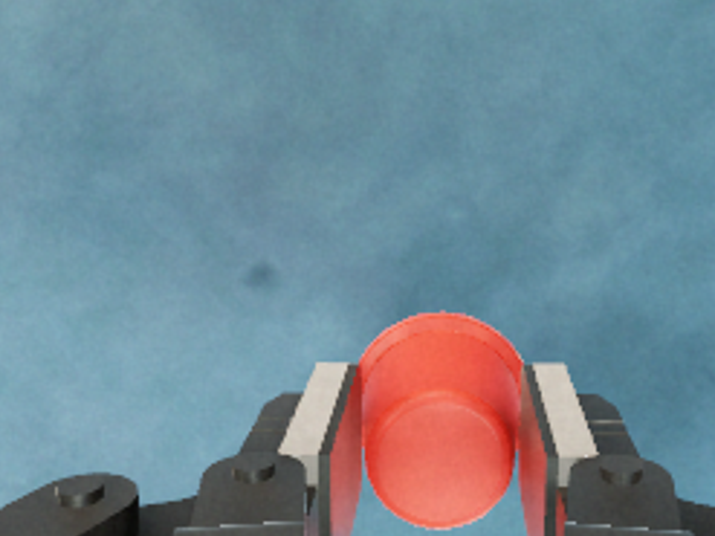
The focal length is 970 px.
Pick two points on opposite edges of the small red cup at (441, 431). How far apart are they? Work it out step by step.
Physical span ≈ 3.6 cm
Edges: (441, 312), (441, 526)
Span in the image = 526 - 312 = 214 px
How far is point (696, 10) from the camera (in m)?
0.204
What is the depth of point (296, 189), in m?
0.211
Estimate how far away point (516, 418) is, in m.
0.158
